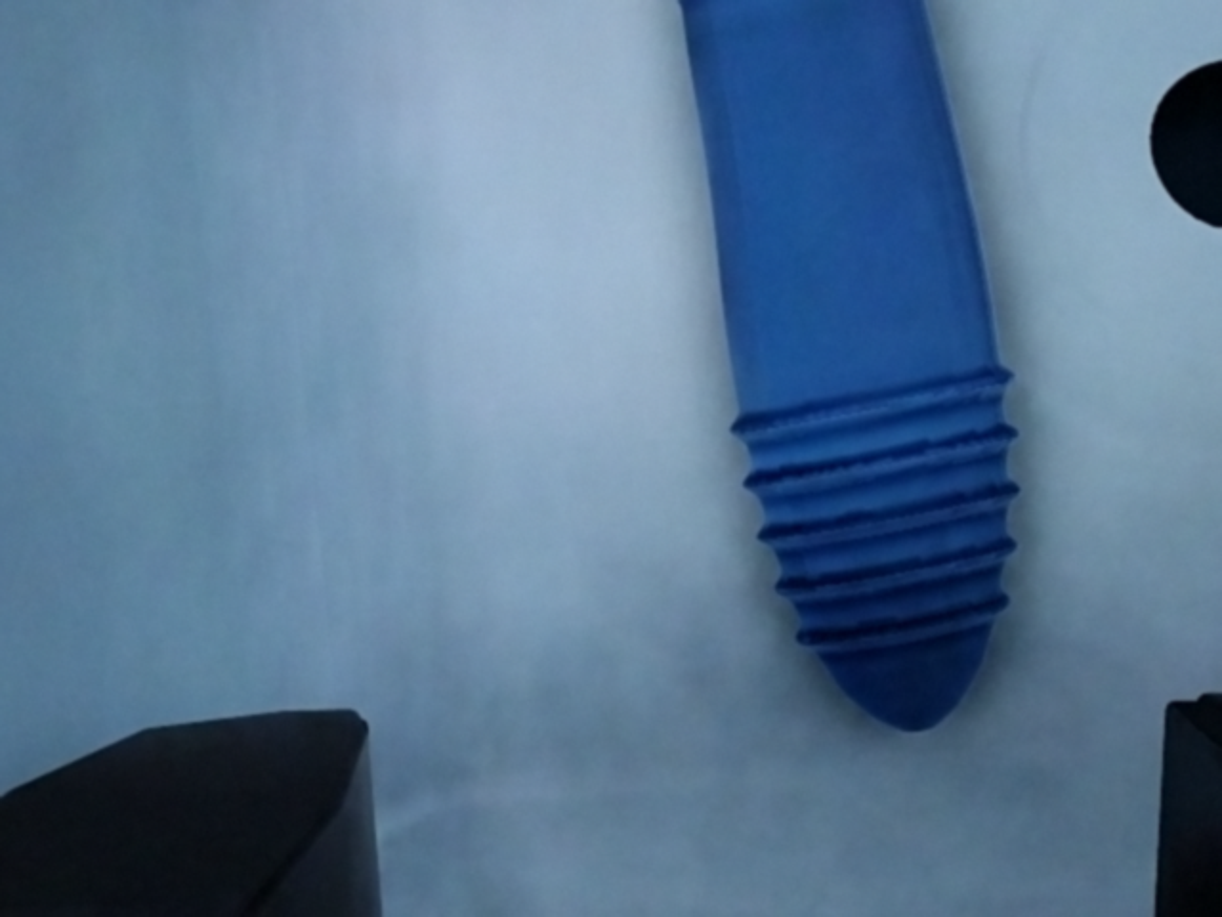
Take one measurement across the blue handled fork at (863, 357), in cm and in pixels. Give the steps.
Physical size ≈ 2.3 cm
Edge pixels: (731, 374), (998, 341)
Size in the image = √((998 − 731)² + (374 − 341)²) = 269 px
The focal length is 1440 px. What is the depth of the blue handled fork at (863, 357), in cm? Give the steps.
Distance = focal length × physical size ÷ size in the image = 1440 × 2.3 ÷ 269 = 12.3 cm
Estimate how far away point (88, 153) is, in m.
0.11
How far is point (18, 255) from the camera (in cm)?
9.8
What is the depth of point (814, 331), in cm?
12.0
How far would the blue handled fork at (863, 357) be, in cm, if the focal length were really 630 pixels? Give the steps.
Distance = focal length × physical size ÷ size in the image = 630 × 2.3 ÷ 269 = 5.4 cm
